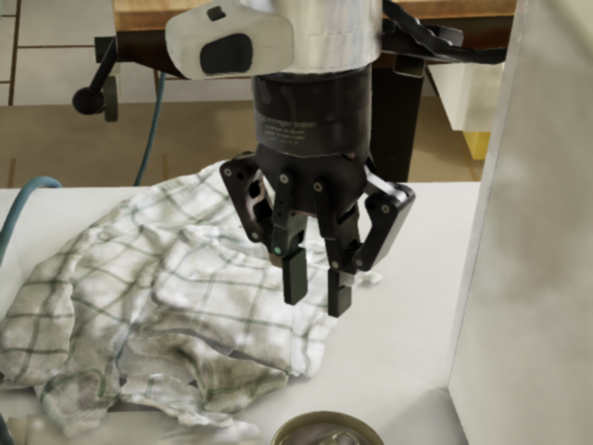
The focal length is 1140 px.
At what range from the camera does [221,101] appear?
2495 mm

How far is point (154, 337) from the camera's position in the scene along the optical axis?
0.783 metres

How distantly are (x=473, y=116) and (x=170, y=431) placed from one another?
5.491 feet

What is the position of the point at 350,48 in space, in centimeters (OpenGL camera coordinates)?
(3.2, 10.2, -66.5)

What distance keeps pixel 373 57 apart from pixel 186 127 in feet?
5.722

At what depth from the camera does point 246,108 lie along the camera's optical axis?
2.480 m

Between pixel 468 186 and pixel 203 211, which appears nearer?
pixel 203 211

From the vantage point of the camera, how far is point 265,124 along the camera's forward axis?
2.305 feet

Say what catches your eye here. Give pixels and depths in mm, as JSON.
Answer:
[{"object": "cable", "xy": [31, 184], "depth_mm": 899}]

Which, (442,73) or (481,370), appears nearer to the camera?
(481,370)

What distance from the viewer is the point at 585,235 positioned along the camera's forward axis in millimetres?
531

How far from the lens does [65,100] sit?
245.5cm

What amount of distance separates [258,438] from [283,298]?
0.435 feet

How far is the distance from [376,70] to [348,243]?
0.587m

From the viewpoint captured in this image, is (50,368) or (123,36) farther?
(123,36)

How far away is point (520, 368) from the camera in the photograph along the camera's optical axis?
62.3 cm

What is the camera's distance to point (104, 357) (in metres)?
0.761

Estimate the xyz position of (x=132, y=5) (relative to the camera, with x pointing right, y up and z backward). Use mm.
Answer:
(-172, 228, -1190)
